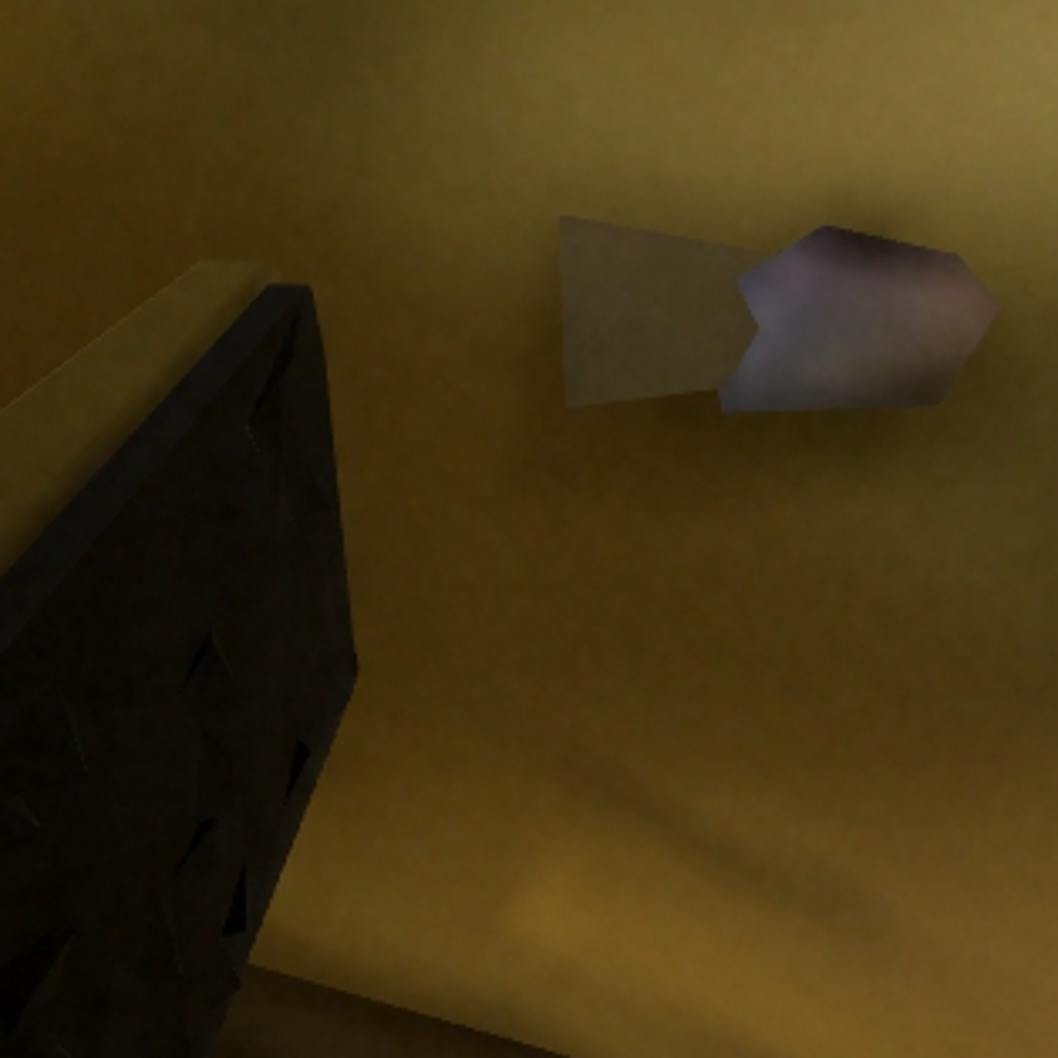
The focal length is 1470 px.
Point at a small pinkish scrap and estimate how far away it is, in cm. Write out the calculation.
Pixel: (621, 301)
Opposite edges: (563, 311), (990, 320)
Size in the image = √((990 - 563)² + (320 - 311)²) = 427 px
Actual size ≈ 3.6 cm
Depth = focal length × actual size / size in the image = 1470 × 3.6 / 427 = 12.4 cm
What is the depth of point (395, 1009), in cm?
14.3
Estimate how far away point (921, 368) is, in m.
0.123
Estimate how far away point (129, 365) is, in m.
0.061
